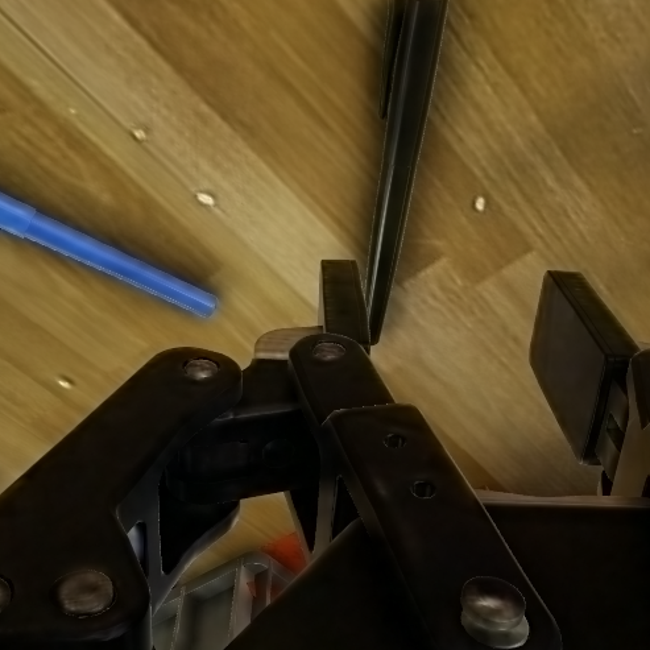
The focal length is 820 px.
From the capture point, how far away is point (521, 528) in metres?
0.095

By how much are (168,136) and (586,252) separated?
0.157 m

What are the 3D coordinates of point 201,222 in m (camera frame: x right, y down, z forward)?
(-0.045, -0.037, 0.298)

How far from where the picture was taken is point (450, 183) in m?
0.289

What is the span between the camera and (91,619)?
0.249 feet

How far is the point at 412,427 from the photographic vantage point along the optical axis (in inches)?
3.93

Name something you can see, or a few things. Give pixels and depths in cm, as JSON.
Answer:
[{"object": "black pen", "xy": [388, 249], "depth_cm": 29.3}, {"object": "blue pen", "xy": [44, 230], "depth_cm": 28.7}]

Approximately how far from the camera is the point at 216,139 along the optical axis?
27.7 centimetres

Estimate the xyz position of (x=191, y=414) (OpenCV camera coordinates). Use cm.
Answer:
(-1.8, 1.2, 10.9)

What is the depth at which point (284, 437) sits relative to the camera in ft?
0.401

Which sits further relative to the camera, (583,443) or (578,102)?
(578,102)

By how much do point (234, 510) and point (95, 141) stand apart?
7.39 inches

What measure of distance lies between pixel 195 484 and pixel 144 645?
1.66 inches

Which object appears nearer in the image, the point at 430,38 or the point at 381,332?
the point at 430,38

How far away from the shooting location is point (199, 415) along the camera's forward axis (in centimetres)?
11.0

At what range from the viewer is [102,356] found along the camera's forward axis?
339 millimetres

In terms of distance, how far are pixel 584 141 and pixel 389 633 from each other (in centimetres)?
23.3

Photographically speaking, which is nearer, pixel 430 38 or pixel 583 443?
pixel 583 443
